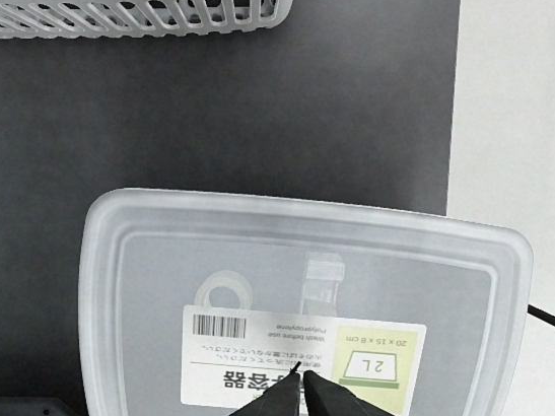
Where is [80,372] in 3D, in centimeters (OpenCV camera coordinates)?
(-16.0, 13.5, 23.0)

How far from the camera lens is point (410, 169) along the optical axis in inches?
8.42

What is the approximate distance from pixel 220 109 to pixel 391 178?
0.451ft

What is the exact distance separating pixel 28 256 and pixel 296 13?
0.893ft

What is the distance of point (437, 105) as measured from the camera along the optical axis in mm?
211

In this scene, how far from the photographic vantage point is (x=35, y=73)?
0.22 metres

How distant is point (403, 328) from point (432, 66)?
18.6 cm

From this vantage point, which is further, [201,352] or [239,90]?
[239,90]

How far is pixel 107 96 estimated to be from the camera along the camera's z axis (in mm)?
217

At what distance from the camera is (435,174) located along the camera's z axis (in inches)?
8.40

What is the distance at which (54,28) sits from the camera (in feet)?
0.62

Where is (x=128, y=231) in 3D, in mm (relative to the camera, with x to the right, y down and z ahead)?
(-65, 11, 126)

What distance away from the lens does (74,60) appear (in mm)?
216

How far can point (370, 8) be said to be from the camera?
0.684 feet

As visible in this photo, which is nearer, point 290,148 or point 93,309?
point 93,309

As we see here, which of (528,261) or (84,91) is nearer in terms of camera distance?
(528,261)

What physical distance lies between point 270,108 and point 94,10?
11.2 centimetres

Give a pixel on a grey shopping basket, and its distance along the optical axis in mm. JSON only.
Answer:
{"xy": [226, 11], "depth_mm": 167}
